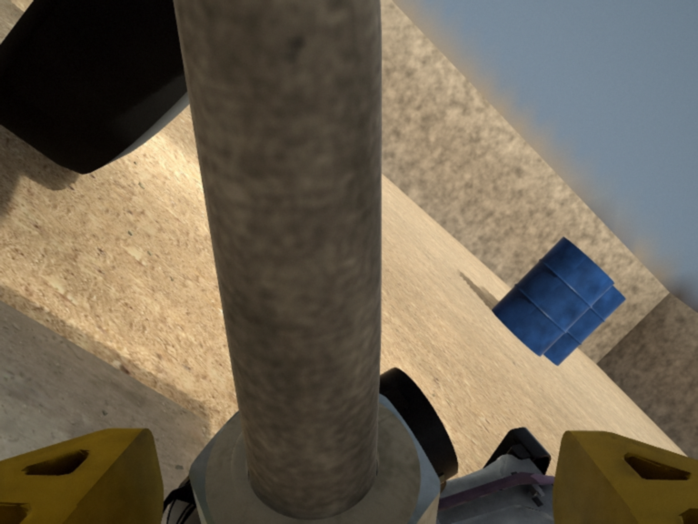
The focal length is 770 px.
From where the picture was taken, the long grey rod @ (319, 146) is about 55 mm away.
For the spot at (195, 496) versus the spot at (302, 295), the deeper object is the spot at (195, 496).
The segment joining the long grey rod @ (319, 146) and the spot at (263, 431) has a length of 33 mm.
